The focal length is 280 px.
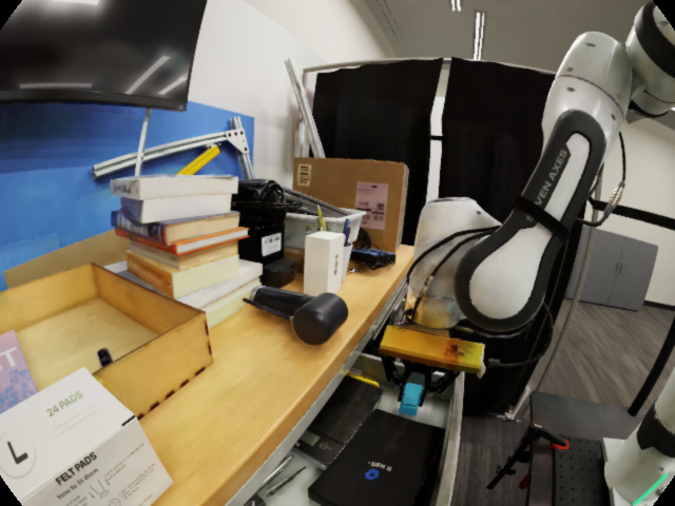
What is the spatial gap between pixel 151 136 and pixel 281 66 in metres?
0.91

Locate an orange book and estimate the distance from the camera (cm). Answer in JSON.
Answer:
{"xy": [208, 239], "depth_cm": 39.5}

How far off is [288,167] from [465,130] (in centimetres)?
101.3

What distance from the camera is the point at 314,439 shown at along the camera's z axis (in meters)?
0.35

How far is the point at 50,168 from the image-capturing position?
44.6 cm

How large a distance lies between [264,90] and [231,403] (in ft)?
4.69

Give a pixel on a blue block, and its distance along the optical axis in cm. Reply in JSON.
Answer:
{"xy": [412, 392], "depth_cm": 44.2}

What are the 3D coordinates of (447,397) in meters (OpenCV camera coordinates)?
(0.218, 0.287, 0.470)

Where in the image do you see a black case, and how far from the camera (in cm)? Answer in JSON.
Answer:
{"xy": [384, 444], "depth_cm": 33.9}

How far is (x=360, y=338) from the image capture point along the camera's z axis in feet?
1.55

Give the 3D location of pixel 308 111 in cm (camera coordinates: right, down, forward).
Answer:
(-13.6, -66.5, 118.7)

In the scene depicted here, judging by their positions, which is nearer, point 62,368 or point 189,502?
point 189,502

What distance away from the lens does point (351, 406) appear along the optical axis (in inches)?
16.78

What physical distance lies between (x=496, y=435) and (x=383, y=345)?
144.1cm

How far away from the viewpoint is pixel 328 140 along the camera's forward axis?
4.905ft

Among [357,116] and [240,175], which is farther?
[357,116]

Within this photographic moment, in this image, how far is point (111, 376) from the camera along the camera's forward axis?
0.17m

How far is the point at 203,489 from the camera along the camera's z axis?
0.15 meters

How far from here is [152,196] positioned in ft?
1.07

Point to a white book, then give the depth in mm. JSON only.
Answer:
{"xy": [256, 268], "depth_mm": 540}
